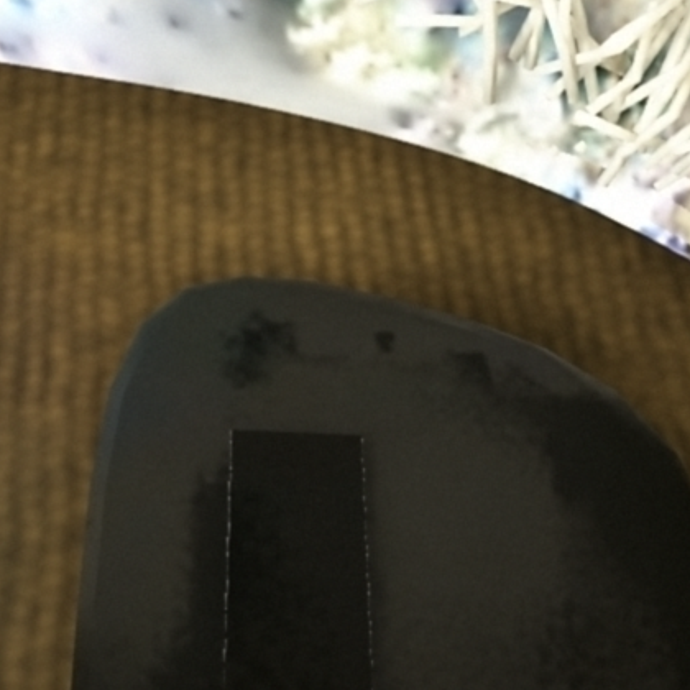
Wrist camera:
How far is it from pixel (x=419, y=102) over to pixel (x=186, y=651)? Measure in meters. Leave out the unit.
0.077
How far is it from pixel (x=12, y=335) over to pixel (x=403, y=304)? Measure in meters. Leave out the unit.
0.064
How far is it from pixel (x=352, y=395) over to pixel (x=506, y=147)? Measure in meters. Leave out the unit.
0.043
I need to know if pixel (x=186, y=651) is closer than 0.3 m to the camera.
Yep.
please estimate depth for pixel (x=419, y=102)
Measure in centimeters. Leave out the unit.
15.5
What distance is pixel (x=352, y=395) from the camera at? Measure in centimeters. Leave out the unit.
14.1
